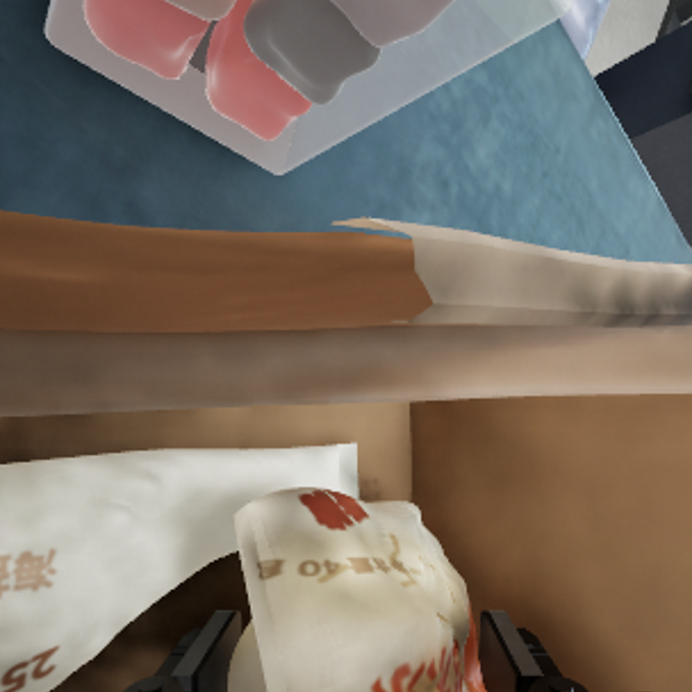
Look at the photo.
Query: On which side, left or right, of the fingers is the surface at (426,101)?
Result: right
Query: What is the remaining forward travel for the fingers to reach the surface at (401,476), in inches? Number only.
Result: 2.3
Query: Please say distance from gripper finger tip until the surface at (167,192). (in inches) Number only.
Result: 6.1
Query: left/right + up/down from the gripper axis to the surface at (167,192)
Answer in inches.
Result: 2.5 left / 5.5 up
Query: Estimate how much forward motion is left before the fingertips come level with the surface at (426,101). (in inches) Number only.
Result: 3.3
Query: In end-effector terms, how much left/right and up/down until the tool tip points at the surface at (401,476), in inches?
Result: 0.6 right / 1.6 up
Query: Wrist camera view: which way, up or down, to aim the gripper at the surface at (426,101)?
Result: up
